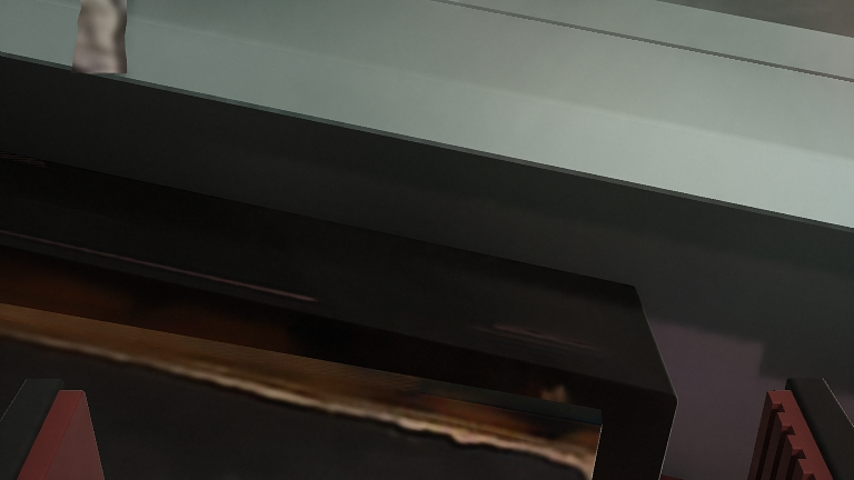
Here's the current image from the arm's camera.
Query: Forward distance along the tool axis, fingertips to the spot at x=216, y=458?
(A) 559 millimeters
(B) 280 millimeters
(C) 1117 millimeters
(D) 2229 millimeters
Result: B
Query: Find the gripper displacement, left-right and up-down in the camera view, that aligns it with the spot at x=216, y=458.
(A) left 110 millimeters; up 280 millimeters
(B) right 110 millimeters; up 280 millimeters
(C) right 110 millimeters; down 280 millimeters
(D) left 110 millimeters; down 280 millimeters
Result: D
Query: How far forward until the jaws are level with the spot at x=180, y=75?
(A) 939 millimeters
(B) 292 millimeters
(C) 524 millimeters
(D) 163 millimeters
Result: D
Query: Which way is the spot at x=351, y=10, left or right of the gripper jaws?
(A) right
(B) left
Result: B
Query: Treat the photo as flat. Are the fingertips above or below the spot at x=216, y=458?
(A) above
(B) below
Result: A
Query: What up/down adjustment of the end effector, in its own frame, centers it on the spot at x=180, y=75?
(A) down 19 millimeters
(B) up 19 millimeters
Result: A
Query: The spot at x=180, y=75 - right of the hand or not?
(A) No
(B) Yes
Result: A
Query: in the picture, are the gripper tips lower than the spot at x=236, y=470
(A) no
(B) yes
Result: A
